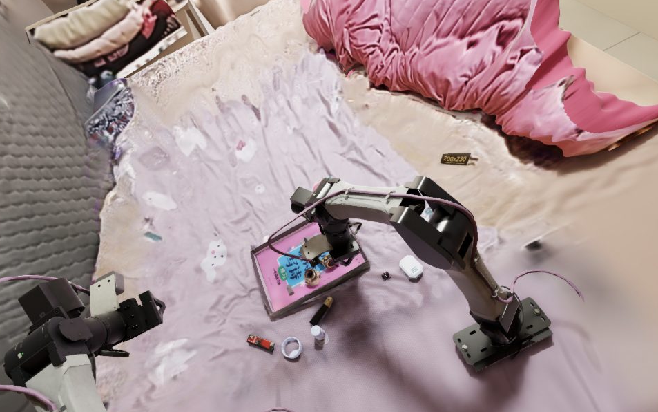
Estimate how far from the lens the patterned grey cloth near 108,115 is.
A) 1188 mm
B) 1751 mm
B
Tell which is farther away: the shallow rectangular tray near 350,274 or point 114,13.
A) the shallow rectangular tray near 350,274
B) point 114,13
B
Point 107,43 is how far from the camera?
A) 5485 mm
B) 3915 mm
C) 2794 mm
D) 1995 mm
D
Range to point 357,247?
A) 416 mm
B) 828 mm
B
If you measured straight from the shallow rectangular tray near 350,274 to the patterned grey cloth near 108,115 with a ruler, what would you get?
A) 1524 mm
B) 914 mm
A
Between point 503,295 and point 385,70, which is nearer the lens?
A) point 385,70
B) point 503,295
B
